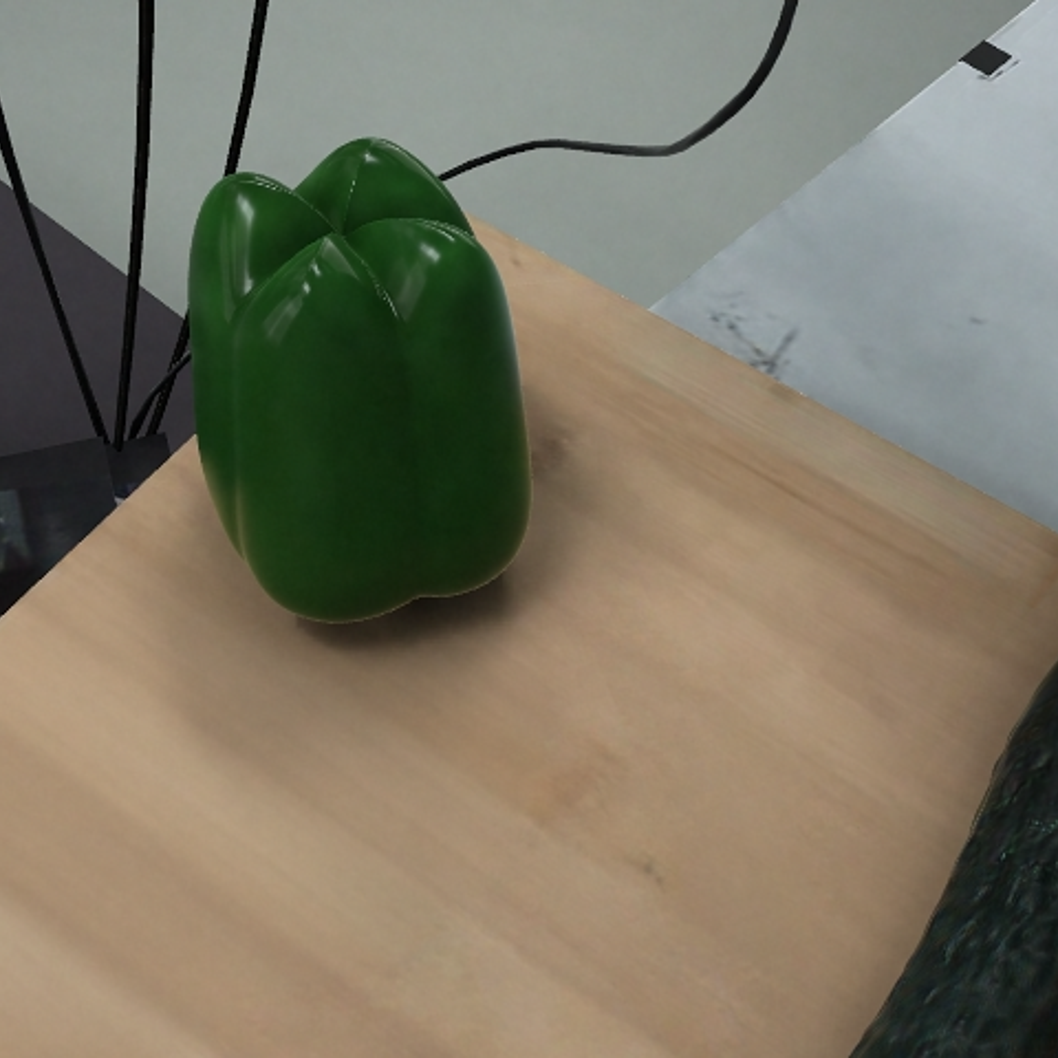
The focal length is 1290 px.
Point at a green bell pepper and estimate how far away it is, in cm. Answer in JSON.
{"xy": [364, 344], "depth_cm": 23.1}
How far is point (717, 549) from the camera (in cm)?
31.0
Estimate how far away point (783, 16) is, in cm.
38.7
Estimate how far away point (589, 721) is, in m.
0.281
